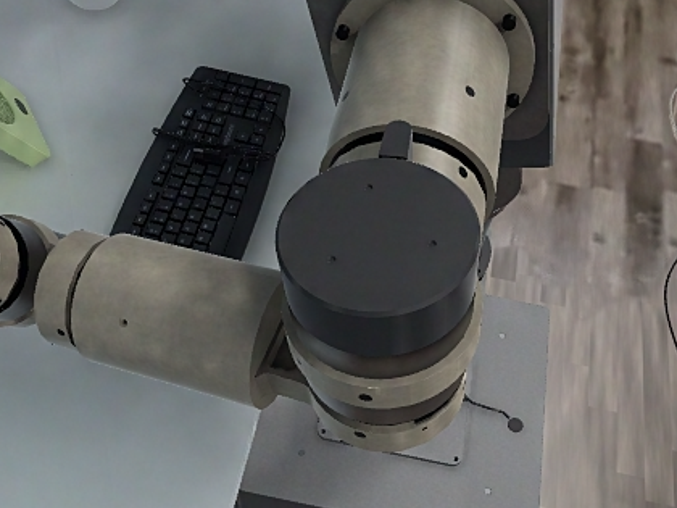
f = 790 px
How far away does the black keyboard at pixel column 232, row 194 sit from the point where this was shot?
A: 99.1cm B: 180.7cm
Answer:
A
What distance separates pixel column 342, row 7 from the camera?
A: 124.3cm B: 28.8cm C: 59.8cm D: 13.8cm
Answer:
C
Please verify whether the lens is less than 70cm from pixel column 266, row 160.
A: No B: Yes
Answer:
A
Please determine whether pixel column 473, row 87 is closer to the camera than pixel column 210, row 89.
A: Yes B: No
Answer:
A
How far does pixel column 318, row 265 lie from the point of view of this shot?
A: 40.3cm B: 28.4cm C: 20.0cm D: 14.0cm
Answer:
A
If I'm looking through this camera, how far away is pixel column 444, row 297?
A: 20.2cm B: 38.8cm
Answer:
B
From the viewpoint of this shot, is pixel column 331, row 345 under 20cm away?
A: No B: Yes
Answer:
A
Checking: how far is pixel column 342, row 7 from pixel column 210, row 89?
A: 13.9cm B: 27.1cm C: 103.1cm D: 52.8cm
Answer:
D
